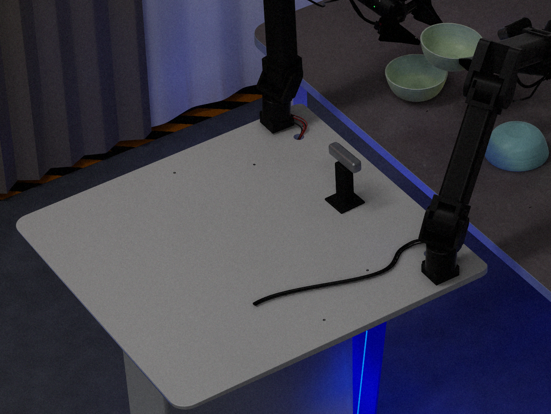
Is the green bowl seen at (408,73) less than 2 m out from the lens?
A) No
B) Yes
A)
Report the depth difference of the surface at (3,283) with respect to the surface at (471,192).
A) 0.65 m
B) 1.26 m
B)
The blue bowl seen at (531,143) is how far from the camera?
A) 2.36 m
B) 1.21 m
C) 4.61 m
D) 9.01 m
C)
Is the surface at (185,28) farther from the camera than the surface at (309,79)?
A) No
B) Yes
B)
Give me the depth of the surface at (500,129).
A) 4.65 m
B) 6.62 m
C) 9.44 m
A)
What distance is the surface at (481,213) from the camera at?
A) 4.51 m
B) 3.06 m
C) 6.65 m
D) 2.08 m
A)
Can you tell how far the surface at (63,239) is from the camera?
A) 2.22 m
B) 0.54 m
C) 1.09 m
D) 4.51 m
D)
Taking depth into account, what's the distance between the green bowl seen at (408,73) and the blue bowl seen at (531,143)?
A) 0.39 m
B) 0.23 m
A)
